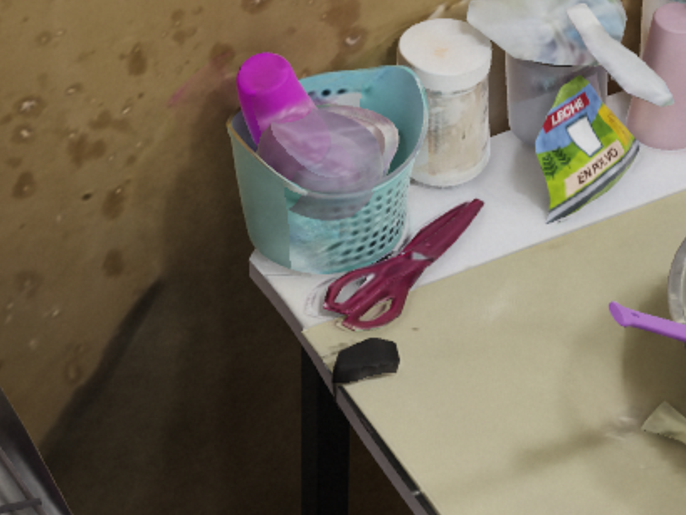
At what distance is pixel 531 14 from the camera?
242.1 centimetres

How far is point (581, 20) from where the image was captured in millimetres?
2382

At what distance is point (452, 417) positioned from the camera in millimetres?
2263

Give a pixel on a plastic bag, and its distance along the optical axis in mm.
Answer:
(573, 34), 2419 mm

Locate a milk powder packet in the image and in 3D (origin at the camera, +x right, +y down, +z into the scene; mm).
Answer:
(583, 146), at (237, -110, 2466)

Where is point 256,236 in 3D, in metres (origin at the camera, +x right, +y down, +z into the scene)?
(-0.083, -0.020, 2.404)

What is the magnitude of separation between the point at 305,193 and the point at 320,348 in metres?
0.146

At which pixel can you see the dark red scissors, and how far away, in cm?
[439, 233], 243.3 cm

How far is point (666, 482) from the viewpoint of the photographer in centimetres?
220.6

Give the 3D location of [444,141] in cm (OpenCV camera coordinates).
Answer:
(9.9, -11.4, 245.4)

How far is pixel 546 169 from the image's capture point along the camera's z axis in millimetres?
2442

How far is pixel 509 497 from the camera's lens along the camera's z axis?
2.191m

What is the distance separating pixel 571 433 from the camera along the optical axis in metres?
2.249

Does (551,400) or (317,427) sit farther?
(317,427)

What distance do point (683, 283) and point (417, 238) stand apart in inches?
12.32

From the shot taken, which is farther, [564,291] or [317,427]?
[317,427]

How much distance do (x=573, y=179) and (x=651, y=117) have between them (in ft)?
0.447

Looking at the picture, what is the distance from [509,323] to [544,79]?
271mm

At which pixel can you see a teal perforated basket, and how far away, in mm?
[350, 243], 2368 mm

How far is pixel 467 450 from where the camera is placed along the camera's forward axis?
2233 millimetres
